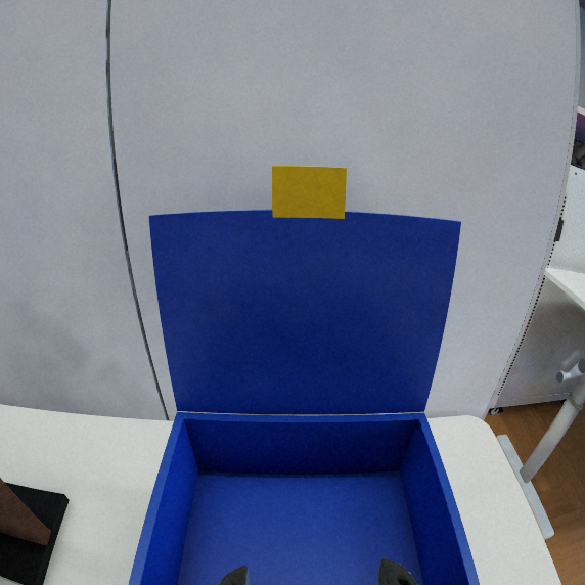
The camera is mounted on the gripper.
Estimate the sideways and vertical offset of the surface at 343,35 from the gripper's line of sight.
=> Right: 3.1 cm / up: 26.7 cm
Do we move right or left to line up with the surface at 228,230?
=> Left
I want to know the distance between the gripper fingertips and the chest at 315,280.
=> 13.7 cm
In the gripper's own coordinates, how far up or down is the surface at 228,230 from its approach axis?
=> Up: 11.0 cm
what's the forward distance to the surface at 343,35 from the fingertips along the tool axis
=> 15.8 cm
